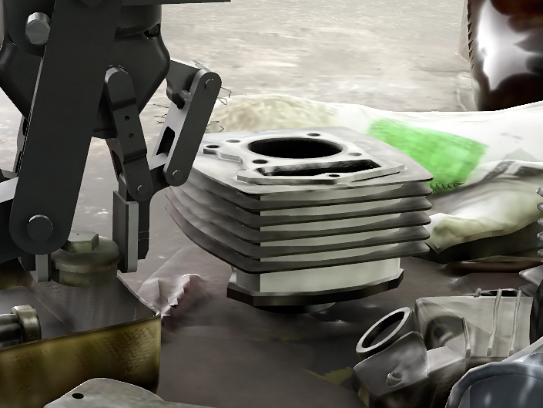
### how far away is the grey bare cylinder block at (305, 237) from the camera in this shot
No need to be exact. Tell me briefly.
Maybe 79 centimeters.

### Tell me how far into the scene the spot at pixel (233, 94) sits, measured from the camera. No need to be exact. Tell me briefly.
Around 139 centimeters.

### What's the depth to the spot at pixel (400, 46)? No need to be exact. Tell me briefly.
163 centimeters or so.

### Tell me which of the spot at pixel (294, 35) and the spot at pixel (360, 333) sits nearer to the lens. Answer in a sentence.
The spot at pixel (360, 333) is nearer the lens.

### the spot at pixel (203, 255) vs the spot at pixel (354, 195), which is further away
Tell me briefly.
Looks like the spot at pixel (203, 255).

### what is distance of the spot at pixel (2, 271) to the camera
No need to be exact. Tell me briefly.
Close to 86 centimeters.

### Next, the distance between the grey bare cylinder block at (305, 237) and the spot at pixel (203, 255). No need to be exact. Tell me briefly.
18 centimeters

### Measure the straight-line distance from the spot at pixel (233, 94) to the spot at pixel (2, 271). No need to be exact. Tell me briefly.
Around 56 centimeters.

